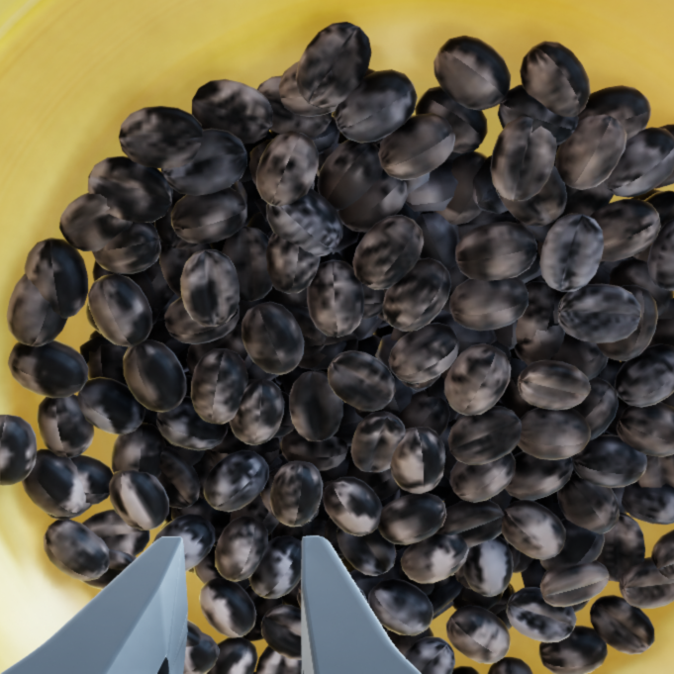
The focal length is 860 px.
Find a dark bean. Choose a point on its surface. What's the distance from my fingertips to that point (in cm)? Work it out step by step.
Where the fingertips would meet: at (244, 576), depth ≈ 11.1 cm
Dark bean: at (239, 475), depth ≈ 12.9 cm
Forward = object depth - fingertip depth = 12.9 - 11.1 = 1.8 cm
Right of the fingertips ≈ -0.2 cm
Down from the fingertips ≈ -0.9 cm
Total distance = sqrt(forward^2 + right^2 + down^2) = sqrt(1.8^2 + (-0.2)^2 + (-0.9)^2) = 2.0 cm
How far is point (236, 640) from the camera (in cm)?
14.1
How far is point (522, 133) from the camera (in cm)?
11.2
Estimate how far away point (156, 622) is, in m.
0.090
